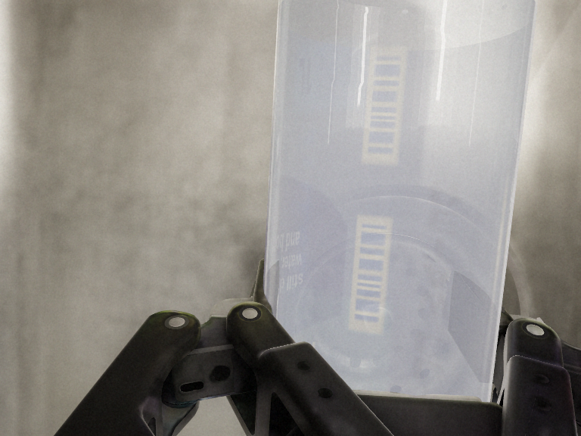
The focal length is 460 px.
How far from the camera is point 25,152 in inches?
6.68

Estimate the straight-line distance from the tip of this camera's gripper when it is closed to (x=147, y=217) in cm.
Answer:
8.5

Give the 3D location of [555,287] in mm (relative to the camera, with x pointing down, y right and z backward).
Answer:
(28, 109, -189)

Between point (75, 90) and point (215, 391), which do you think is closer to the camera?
point (215, 391)

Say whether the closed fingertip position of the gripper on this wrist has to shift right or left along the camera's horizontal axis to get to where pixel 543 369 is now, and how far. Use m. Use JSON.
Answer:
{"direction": "right", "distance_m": 0.028}

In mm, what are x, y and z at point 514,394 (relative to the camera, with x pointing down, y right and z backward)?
(35, 44, -91)

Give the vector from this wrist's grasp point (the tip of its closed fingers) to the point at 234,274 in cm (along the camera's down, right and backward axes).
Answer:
(-0.1, -4.9, -0.9)

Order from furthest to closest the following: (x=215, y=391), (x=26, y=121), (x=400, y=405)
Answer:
(x=26, y=121) → (x=215, y=391) → (x=400, y=405)

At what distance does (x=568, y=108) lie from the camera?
179mm

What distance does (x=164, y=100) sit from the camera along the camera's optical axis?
172 mm

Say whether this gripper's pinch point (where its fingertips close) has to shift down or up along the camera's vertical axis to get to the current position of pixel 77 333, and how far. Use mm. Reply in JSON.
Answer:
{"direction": "down", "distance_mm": 22}

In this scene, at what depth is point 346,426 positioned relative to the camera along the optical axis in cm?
8.0

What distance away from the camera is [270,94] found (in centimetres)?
17.4

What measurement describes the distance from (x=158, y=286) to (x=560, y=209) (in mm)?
163

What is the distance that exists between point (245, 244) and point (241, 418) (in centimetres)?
7.6

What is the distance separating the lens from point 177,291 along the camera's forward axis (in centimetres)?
18.2

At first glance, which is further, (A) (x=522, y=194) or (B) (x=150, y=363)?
(A) (x=522, y=194)

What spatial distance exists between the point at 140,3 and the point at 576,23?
16.3cm

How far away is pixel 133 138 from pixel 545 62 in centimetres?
15.9

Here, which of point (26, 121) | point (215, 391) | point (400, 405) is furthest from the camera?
point (26, 121)

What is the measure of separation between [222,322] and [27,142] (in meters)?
0.105

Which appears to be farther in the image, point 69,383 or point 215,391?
point 69,383

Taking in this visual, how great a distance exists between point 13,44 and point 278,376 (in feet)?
0.498

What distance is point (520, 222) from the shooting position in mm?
185

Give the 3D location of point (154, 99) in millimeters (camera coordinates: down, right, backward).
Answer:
(-44, -51, -171)

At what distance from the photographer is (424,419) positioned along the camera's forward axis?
0.302 ft

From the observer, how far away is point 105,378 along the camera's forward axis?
93mm
